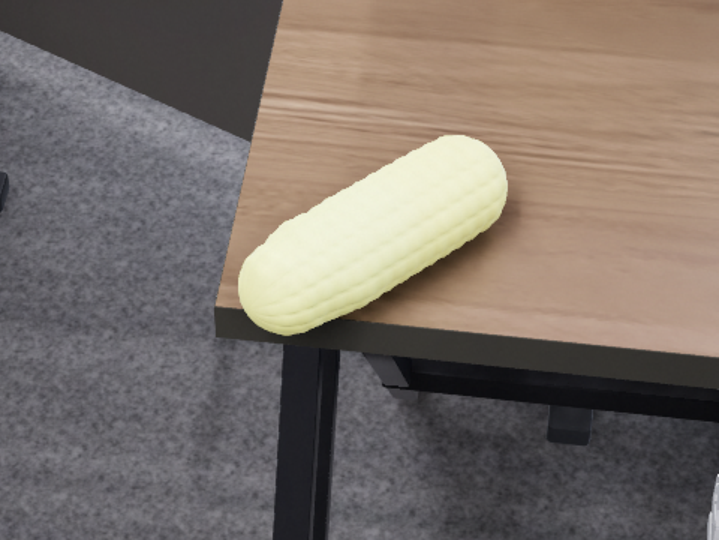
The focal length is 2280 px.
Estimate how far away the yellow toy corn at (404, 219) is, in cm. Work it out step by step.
Physical span ≈ 9.4 cm
Edges: (244, 309), (501, 165)
Span in the image = √((501 − 244)² + (309 − 165)²) = 295 px
Distance from the camera = focal length × physical span / span in the image = 2280 × 9.4 / 295 = 72.7 cm
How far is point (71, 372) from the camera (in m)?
1.620
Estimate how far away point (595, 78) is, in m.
0.768
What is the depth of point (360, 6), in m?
0.796
